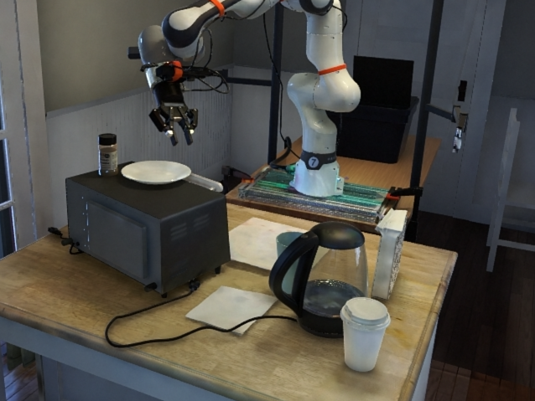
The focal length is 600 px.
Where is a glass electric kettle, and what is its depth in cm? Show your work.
Location: (321, 288)
Endpoints: (296, 316), (357, 228)
Apparent size = √((357 − 296)² + (316 − 228)²) = 107 px
True size ≈ 22.2 cm
Depth = focal length × true size / apparent size = 600 × 22.2 / 107 = 124.5 cm
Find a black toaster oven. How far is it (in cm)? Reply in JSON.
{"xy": [179, 229], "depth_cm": 132.9}
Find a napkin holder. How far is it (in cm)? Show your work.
Location: (386, 229)
Endpoints: (373, 296), (393, 210)
Apparent size = √((393 − 373)² + (296 − 210)²) = 88 px
True size ≈ 21.0 cm
Depth = focal length × true size / apparent size = 600 × 21.0 / 88 = 143.2 cm
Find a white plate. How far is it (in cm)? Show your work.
Location: (172, 173)
Endpoints: (121, 172), (190, 172)
Apparent size = 190 − 121 = 69 px
True size ≈ 17.0 cm
Depth = focal length × true size / apparent size = 600 × 17.0 / 69 = 147.8 cm
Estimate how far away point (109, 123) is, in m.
3.411
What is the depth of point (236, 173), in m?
2.124
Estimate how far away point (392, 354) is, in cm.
119.3
